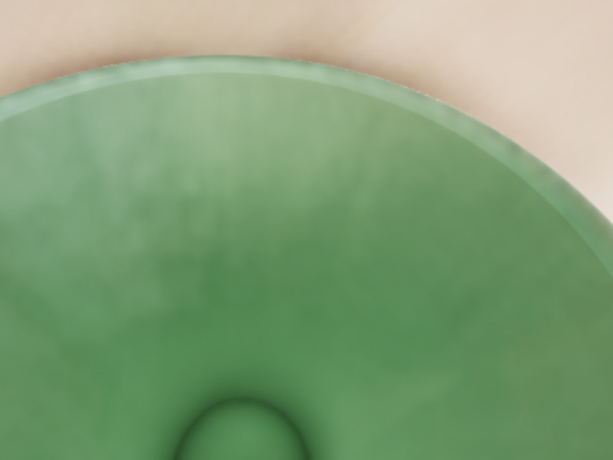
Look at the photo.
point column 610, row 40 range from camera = 0.070 meters
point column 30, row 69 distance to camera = 0.060 meters
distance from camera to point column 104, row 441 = 0.084 meters
